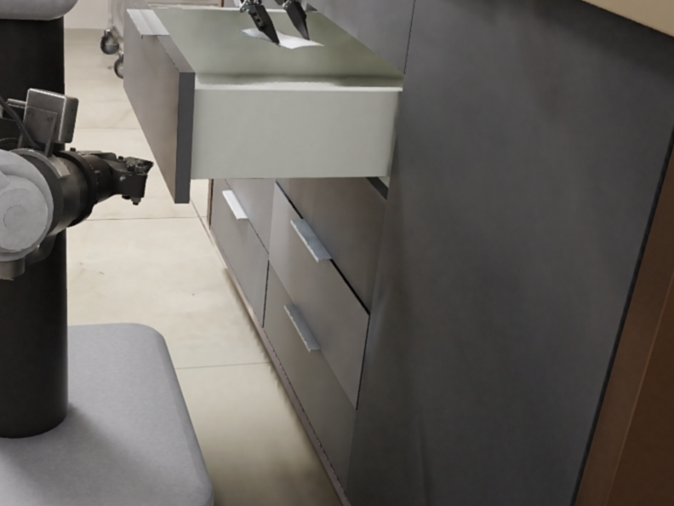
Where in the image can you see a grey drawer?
[309, 267]

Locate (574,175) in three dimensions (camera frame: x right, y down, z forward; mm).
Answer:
(199, -65, 843)

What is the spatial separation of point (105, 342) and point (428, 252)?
59.6 centimetres

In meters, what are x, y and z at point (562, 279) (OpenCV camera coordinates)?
(0.195, 0.024, 0.864)

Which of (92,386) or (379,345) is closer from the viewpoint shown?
(379,345)

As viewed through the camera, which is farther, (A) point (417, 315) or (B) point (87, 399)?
(B) point (87, 399)

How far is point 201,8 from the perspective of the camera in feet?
5.05

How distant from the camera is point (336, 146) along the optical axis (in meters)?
1.22

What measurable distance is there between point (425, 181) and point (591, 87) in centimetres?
33.7

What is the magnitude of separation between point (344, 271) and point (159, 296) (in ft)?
2.92

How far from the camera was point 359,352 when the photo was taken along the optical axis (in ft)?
4.43

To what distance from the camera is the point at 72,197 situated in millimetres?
877

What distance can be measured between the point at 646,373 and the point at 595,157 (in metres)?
0.18

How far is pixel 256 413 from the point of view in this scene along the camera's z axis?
5.971 ft

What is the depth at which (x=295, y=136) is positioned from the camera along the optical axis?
3.912 ft

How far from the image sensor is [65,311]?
1.24 metres

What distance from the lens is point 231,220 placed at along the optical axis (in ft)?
6.82
